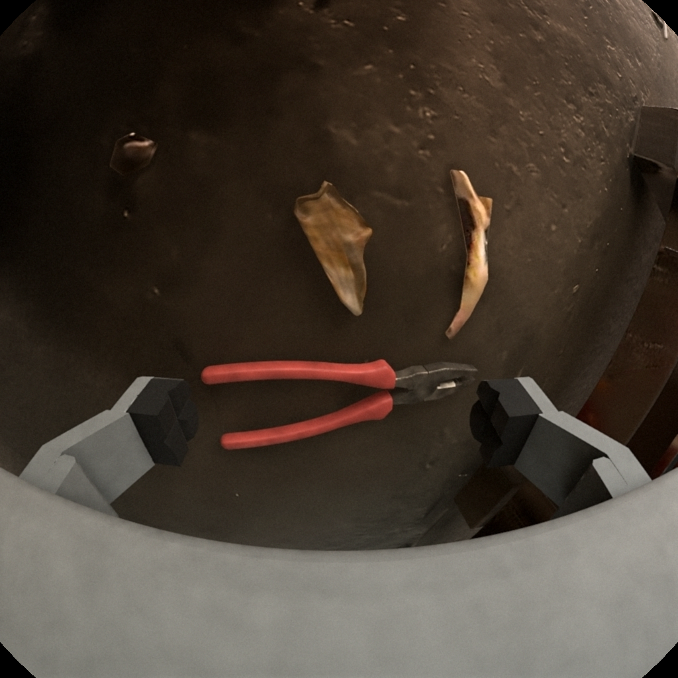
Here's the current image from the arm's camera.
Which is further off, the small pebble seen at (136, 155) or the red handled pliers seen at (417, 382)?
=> Looks like the red handled pliers.
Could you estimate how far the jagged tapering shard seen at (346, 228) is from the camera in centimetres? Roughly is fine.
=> It's about 17 cm away.
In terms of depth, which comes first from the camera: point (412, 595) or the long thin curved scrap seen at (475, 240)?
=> Point (412, 595) is the nearer one.
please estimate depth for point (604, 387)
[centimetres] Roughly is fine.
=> It's roughly 24 cm from the lens.
